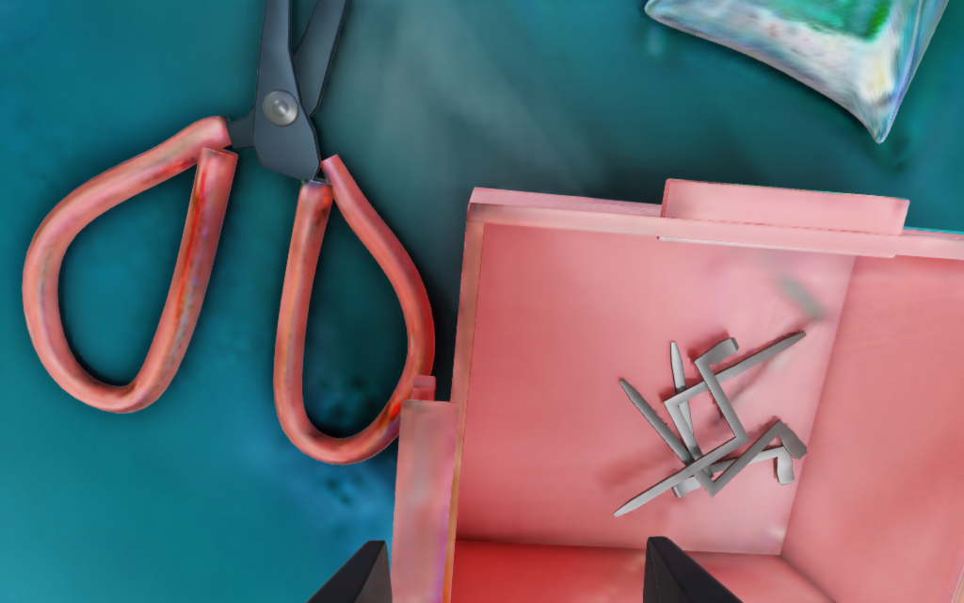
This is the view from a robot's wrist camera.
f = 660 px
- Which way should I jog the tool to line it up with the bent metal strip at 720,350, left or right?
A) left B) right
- B) right
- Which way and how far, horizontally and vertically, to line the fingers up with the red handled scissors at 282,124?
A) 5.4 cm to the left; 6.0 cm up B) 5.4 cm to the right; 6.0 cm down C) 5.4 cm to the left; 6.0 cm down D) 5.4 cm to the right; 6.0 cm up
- A) 5.4 cm to the left; 6.0 cm up
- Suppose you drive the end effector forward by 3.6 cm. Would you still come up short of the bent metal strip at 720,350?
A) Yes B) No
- A) Yes
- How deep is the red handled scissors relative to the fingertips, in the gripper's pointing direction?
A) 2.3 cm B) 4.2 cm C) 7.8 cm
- C) 7.8 cm
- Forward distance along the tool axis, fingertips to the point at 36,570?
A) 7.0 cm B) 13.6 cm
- A) 7.0 cm
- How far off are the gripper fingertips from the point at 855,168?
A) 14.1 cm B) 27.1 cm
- A) 14.1 cm
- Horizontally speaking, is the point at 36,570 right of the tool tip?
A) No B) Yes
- A) No
